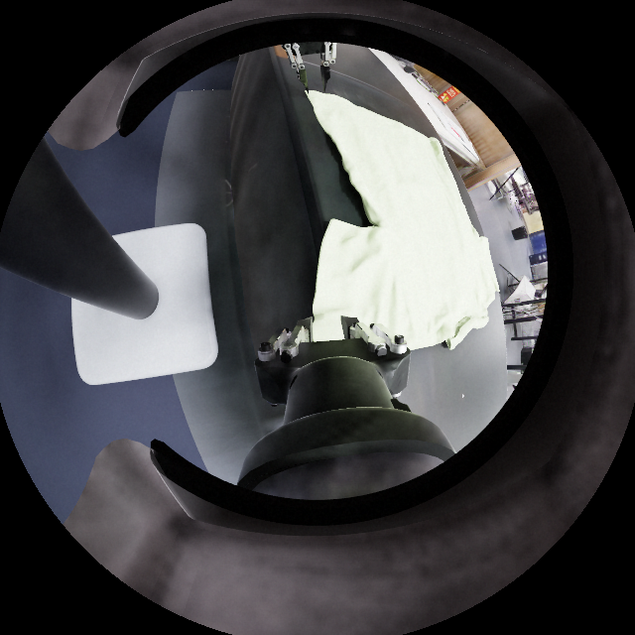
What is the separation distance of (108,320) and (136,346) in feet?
0.423

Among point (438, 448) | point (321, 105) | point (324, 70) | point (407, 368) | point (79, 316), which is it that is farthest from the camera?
point (79, 316)

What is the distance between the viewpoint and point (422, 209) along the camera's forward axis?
0.382 meters

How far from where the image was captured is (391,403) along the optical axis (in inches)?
2.96

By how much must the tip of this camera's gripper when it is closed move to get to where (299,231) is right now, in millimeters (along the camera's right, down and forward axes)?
(-39, -137, 98)

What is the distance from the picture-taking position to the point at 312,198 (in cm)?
28.9

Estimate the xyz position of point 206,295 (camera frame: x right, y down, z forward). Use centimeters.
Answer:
(-33.6, -6.8, 63.0)

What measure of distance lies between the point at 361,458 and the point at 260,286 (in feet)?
2.021

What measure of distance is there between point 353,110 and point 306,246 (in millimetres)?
361

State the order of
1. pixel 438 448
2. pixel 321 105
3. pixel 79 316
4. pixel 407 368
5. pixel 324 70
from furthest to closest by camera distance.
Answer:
pixel 79 316, pixel 321 105, pixel 324 70, pixel 407 368, pixel 438 448

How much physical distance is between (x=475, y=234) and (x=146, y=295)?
87.1cm

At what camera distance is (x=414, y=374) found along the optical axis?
1.054 feet

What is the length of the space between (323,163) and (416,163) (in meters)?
0.276

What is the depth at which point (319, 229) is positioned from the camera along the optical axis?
0.937 ft

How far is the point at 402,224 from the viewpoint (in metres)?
0.328

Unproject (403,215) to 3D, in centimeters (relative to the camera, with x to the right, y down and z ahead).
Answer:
(14.6, -17.3, 33.9)

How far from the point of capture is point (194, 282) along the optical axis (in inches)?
24.21

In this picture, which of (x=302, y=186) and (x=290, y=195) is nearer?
(x=302, y=186)

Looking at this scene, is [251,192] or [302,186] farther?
[251,192]

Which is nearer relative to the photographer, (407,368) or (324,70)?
(407,368)

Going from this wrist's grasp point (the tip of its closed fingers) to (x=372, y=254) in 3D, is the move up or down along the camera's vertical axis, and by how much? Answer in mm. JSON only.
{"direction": "up", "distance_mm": 85}

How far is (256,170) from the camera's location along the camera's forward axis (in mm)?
514

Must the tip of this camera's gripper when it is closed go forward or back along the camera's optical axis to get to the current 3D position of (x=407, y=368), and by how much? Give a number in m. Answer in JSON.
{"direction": "back", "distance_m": 0.118}

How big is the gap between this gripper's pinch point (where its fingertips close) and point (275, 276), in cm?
27.6

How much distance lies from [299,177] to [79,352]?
31.11 inches

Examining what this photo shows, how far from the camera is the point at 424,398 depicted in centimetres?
32.8

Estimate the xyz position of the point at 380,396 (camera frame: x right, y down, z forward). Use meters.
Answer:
(0.022, 0.028, 0.075)
